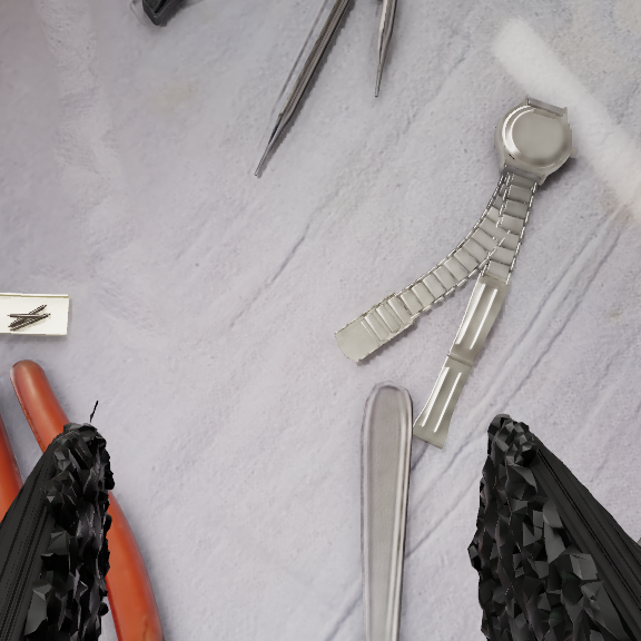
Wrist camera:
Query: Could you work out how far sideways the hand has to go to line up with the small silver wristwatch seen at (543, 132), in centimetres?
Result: Right 10.7 centimetres.
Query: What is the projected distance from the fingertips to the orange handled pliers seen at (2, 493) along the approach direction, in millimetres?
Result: 117 millimetres.
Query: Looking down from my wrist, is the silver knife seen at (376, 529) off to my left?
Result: No.
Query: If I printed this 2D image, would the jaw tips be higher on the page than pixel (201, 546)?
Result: Yes.
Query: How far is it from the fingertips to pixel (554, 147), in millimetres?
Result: 270 millimetres.
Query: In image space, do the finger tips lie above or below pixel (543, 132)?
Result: Below.
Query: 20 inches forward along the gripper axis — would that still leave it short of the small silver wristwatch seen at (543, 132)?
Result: No.
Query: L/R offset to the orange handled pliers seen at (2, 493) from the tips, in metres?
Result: Left 0.076 metres.
